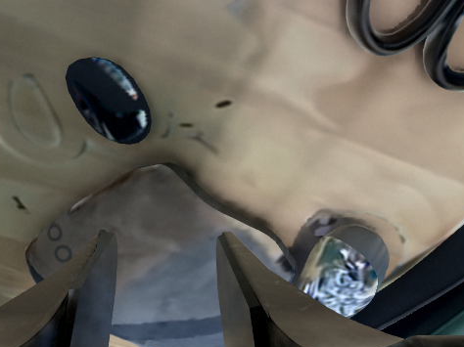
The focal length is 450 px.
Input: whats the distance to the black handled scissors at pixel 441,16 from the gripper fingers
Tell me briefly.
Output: Around 11.8 cm, I'd say.
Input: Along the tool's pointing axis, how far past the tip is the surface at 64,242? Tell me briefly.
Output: 3.7 cm from the fingertips.
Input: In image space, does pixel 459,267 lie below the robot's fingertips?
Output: Yes.
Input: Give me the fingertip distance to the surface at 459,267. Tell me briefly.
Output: It's 16.8 cm.
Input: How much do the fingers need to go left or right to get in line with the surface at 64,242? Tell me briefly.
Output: Around 5.0 cm left.
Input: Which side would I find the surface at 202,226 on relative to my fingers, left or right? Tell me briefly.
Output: Right, as far as I can tell.
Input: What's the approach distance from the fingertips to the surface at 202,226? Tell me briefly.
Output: 3.5 cm more.
